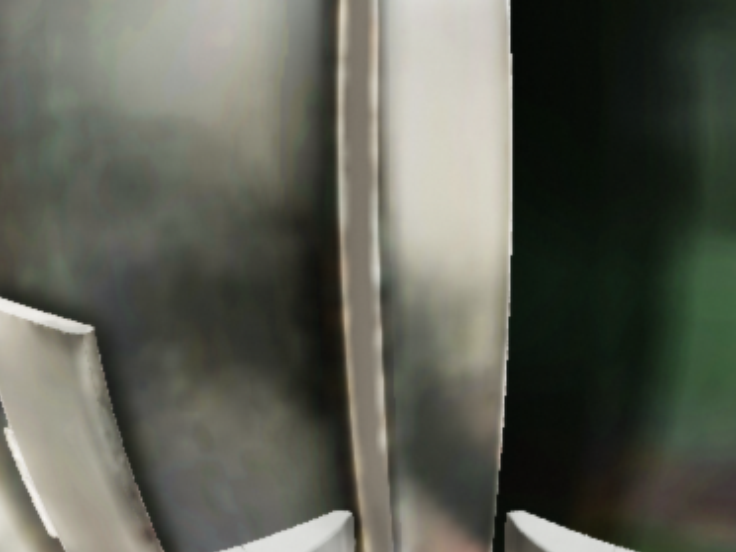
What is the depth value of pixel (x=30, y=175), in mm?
roughly 95 millimetres
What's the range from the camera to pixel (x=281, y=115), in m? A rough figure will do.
roughly 0.10 metres
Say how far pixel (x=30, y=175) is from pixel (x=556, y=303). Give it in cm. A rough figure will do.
roughly 15 centimetres
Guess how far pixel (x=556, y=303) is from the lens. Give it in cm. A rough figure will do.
roughly 13 centimetres
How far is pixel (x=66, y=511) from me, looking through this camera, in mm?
roughly 109 millimetres
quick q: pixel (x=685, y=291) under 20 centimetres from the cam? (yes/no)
yes
